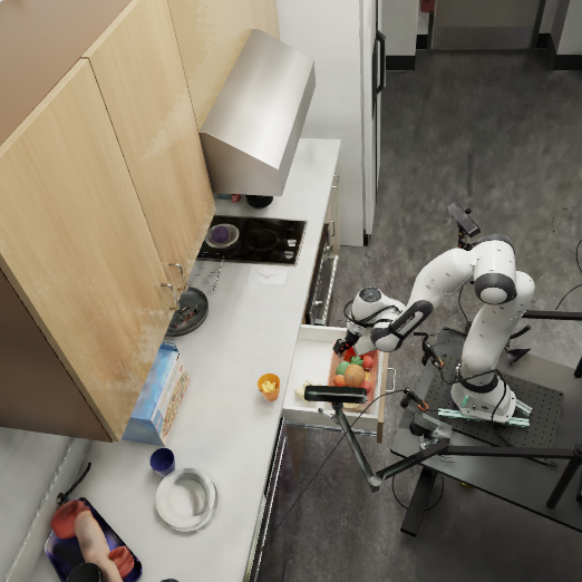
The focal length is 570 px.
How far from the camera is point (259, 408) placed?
202.9 centimetres

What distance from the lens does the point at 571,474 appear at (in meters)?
1.644

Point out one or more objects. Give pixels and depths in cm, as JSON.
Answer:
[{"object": "navy tray", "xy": [73, 539], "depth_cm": 177.4}, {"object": "freezer door", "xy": [369, 133], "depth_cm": 313.5}, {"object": "cabinet door", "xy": [171, 172], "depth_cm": 160.6}, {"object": "oven door", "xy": [328, 272], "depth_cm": 297.2}]

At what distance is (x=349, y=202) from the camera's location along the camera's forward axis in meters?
3.521

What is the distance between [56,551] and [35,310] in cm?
105.0

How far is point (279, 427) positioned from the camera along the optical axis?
80.32 inches

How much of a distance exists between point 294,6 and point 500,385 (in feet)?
6.387

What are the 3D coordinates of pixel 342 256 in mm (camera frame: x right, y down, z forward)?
(339, -223, 3751)

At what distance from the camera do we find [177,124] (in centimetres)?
162.6

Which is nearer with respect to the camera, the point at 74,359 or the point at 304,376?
the point at 74,359

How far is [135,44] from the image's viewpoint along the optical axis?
4.427 ft

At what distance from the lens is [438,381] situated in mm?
2174

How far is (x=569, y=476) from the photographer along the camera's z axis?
1656mm

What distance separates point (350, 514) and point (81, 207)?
6.544 feet

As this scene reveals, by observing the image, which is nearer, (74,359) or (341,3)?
(74,359)

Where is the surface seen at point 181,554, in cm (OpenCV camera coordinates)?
(-32.6, 78.2, 171.8)

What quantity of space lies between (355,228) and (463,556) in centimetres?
198.3

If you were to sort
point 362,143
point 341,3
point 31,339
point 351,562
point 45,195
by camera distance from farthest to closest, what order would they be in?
point 362,143 → point 341,3 → point 351,562 → point 31,339 → point 45,195
